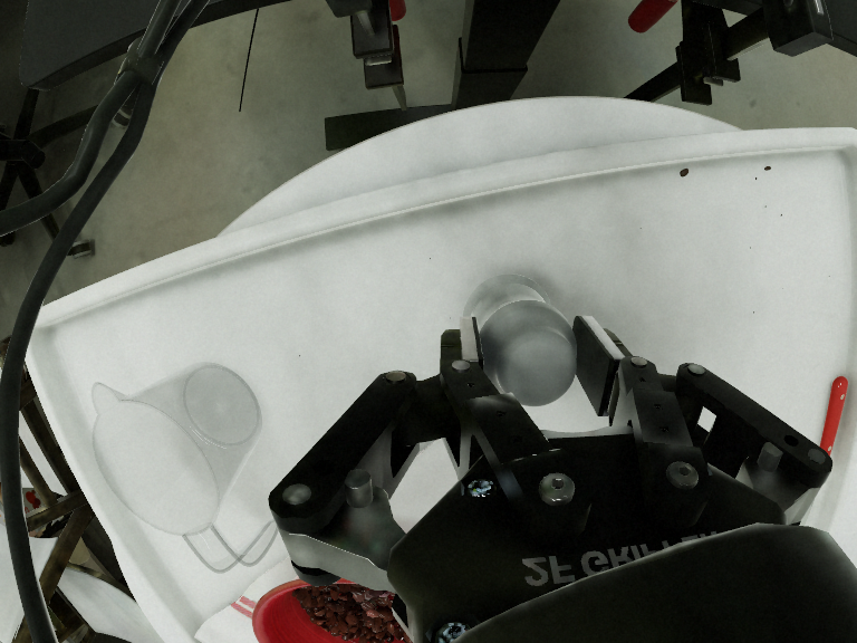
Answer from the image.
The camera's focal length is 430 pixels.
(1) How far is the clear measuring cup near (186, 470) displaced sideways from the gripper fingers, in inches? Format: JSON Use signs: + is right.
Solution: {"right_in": -7.5}
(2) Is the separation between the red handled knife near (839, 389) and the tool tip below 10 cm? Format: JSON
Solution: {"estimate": false}
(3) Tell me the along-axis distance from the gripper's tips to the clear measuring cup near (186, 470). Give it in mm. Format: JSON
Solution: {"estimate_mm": 21}
